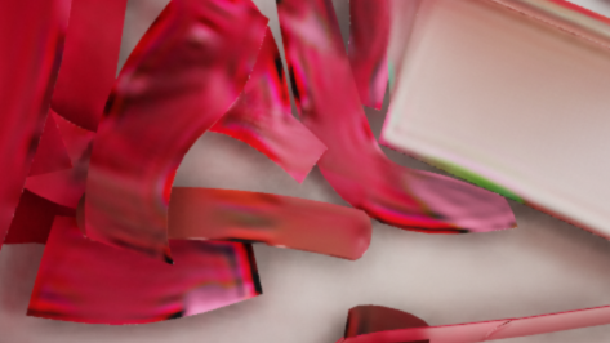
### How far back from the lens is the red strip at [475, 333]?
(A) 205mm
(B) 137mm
(B) 137mm

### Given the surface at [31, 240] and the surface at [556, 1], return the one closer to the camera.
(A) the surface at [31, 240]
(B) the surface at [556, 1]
(A) the surface at [31, 240]

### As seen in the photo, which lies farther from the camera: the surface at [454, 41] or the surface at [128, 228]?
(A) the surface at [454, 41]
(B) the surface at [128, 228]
(A) the surface at [454, 41]

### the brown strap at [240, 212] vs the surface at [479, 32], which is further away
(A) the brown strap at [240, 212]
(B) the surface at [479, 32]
(B) the surface at [479, 32]

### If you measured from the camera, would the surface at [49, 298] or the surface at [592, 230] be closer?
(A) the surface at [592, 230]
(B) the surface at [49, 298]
(B) the surface at [49, 298]

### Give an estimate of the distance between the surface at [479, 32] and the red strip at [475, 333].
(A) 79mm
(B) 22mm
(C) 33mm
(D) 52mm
(A) 79mm

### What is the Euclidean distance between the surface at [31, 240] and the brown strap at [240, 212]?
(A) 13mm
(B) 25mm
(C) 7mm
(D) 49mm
(D) 49mm

